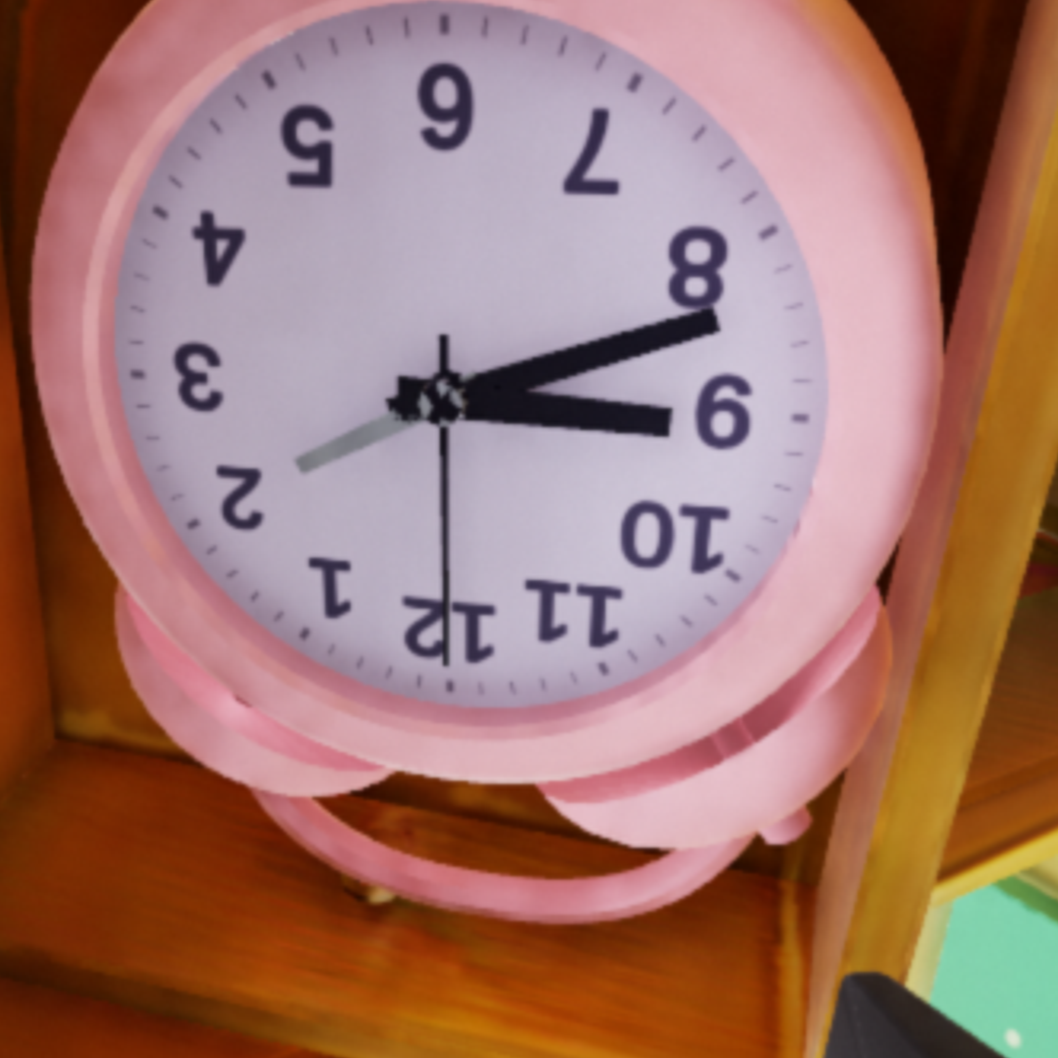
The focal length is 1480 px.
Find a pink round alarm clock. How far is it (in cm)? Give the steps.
Position in the image: (476, 304)
Endpoints: (47, 430), (936, 430)
Apparent size = 936 - 47 = 889 px
Actual size ≈ 8.8 cm
Distance = focal length * actual size / apparent size = 1480 * 8.8 / 889 = 14.7 cm
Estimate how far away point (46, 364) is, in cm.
15.4
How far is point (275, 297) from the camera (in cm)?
14.7
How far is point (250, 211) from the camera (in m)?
0.143
